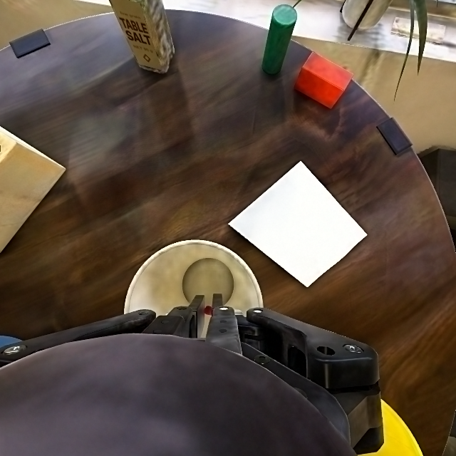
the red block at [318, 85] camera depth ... 25.2 cm
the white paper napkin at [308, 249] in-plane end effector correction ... Right: 11.3 cm and up: 4.6 cm
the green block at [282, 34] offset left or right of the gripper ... Right: 7.7 cm
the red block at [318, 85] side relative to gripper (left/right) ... Right
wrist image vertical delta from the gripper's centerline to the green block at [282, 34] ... Up: 29.1 cm
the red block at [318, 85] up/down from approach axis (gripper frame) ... Up: 25.5 cm
